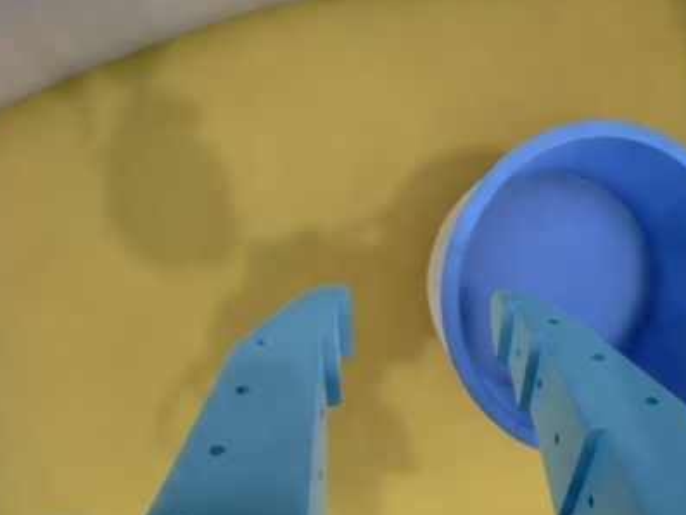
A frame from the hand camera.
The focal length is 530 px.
(1) What is the depth value of point (527, 130)?
1: 39.6 centimeters
2: 6.9 centimeters
3: 12.4 centimeters
4: 22.1 centimeters
Solution: 4
(2) What is the depth value of point (557, 123)?
1: 13.7 centimeters
2: 22.0 centimeters
Solution: 2
(3) What is the depth value of point (211, 18)?
1: 22.9 centimeters
2: 15.8 centimeters
3: 48.2 centimeters
4: 33.2 centimeters
Solution: 1
